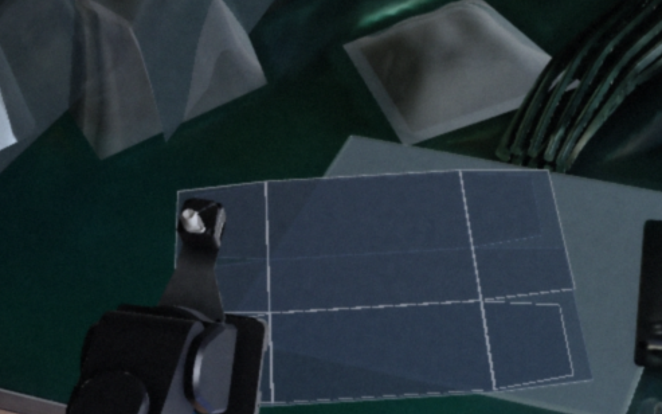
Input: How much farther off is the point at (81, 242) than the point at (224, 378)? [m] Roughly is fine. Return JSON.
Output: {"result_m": 0.3}
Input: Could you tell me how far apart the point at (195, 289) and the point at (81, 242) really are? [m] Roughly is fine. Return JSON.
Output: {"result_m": 0.3}
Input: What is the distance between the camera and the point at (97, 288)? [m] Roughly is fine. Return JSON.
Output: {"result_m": 1.6}
